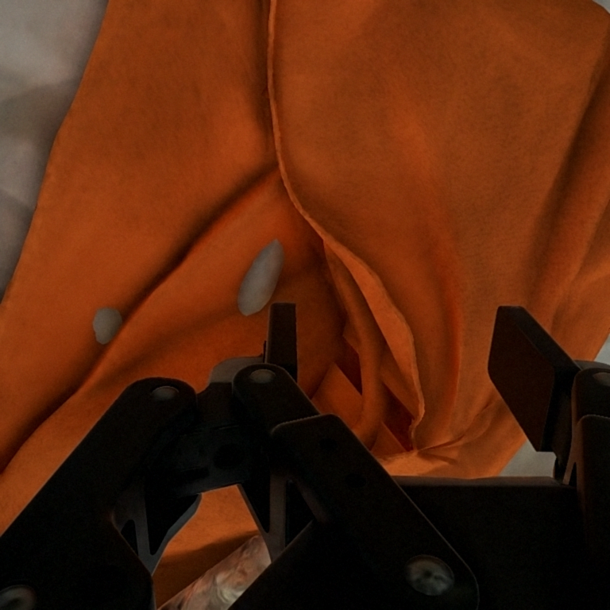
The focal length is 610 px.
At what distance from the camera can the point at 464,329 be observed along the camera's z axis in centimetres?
23.6

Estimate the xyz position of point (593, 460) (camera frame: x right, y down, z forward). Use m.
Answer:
(0.044, 0.024, 0.092)

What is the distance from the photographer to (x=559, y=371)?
130 mm

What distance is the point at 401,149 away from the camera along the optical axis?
0.233 metres

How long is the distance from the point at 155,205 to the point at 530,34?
15.7 centimetres

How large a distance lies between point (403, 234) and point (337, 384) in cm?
7.0

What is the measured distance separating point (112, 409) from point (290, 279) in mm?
178

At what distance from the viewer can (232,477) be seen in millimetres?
121

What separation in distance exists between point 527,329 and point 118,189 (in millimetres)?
163

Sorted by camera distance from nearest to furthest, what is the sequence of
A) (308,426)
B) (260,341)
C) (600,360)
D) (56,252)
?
(308,426) < (56,252) < (260,341) < (600,360)

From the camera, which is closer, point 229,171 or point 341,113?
point 341,113

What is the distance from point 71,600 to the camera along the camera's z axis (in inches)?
2.83

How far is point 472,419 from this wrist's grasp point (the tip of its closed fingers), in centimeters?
11.5

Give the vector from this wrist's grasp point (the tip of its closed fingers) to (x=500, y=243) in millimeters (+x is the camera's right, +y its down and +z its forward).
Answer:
(52, -31, 68)

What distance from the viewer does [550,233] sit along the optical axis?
0.866 feet

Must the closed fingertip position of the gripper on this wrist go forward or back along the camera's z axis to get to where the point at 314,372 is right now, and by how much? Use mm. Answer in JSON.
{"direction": "forward", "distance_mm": 99}

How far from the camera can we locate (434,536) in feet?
0.253

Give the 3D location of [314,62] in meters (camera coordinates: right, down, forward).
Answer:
(0.003, -0.091, 0.227)

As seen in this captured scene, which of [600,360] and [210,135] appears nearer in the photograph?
[210,135]

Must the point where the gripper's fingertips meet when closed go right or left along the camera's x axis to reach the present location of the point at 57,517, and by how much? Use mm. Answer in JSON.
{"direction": "left", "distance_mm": 59}

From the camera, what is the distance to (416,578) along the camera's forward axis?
70 millimetres

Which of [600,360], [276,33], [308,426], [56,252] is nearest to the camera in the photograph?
[308,426]

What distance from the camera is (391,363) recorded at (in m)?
0.240

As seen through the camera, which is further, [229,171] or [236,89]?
[229,171]

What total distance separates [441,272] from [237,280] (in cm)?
9.0

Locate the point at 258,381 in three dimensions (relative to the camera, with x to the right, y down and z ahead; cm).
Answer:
(-0.9, 1.5, 11.8)
